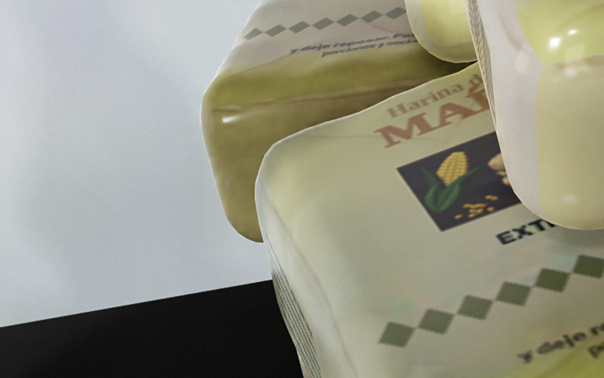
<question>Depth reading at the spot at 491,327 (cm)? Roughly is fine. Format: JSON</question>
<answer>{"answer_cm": 28}</answer>
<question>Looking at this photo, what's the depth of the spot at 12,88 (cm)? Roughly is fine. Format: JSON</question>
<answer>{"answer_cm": 85}</answer>
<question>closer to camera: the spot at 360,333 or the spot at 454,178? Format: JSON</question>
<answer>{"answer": "spot at 360,333"}</answer>
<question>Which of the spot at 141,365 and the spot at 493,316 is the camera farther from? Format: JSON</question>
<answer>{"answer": "spot at 141,365"}</answer>
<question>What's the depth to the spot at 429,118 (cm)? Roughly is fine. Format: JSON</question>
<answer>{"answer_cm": 37}</answer>
